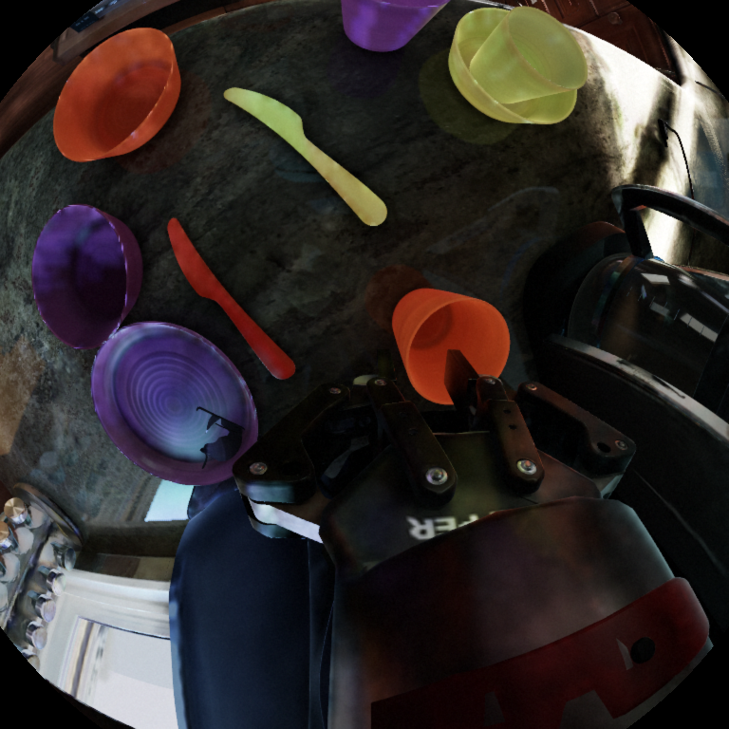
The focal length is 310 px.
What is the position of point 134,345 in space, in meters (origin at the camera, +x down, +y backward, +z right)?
(-0.017, -0.235, -0.216)

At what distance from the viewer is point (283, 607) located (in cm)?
19.1

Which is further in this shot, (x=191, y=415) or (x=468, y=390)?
(x=191, y=415)

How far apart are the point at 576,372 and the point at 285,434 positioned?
25.2cm

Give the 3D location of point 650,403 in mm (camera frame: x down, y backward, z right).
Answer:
(26, -141, 189)

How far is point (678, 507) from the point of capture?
128 millimetres

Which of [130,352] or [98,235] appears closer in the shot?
[98,235]

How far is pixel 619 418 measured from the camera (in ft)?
0.61

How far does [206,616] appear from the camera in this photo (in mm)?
180

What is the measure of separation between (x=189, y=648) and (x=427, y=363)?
13.37 inches

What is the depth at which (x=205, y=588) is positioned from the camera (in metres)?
0.20

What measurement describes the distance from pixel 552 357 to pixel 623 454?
0.21m

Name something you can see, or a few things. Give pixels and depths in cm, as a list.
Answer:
- red knife [192,262]: 21.6 cm
- yellow green cup [515,70]: 12.7 cm
- purple bowl [90,293]: 20.5 cm
- purple plate [159,426]: 27.3 cm
- yellow utensil [373,208]: 21.9 cm
- orange bowl [142,97]: 14.2 cm

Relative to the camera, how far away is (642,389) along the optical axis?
0.14 m

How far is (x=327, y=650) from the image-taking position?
17.5cm

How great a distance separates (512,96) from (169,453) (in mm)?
480

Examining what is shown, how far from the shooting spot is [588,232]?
0.24 meters

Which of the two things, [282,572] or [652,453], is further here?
[282,572]
